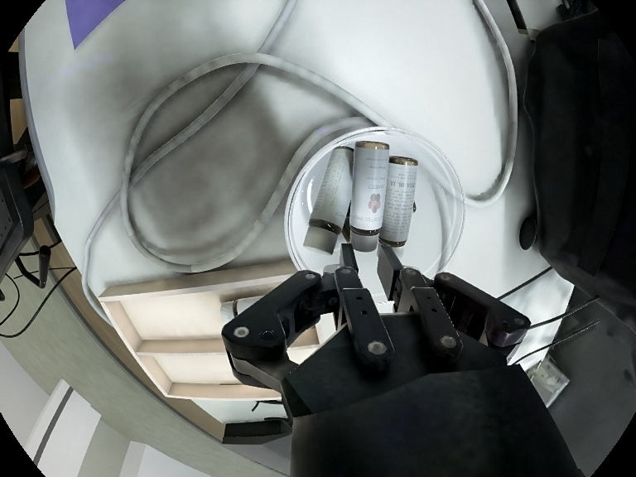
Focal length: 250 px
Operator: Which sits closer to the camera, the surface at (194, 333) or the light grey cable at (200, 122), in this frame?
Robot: the light grey cable at (200, 122)
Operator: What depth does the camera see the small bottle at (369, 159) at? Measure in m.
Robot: 0.149 meters
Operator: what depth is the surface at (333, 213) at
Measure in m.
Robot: 0.161 meters
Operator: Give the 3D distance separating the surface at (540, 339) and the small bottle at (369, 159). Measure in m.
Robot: 0.574 meters
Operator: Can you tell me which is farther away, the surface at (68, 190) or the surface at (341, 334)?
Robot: the surface at (68, 190)
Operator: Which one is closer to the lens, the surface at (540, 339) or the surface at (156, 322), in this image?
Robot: the surface at (156, 322)
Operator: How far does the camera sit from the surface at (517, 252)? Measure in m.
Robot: 0.251 meters
